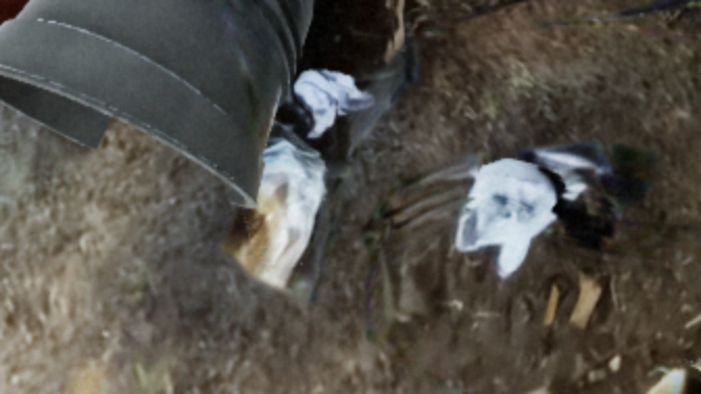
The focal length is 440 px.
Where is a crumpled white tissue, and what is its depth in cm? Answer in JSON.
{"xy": [318, 101], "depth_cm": 31.1}
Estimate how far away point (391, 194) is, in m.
0.30
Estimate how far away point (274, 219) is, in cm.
28.9
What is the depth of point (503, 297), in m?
0.30
